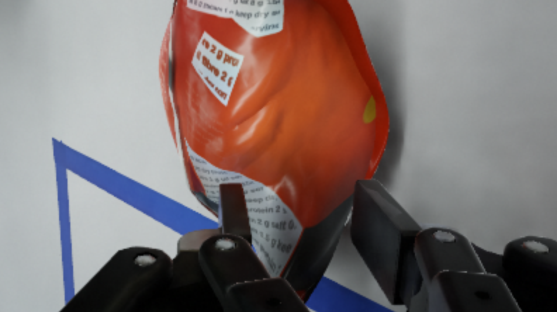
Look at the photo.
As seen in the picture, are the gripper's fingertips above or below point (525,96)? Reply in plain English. The gripper's fingertips appear below point (525,96) in the picture.
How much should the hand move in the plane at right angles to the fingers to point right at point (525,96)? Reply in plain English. Slide 0.089m to the right and 0.030m up.
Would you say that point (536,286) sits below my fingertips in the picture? Yes.
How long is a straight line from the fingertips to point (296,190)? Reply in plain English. 0.032m from the fingertips.
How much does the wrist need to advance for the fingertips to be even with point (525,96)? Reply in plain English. That'd be 0.030m.
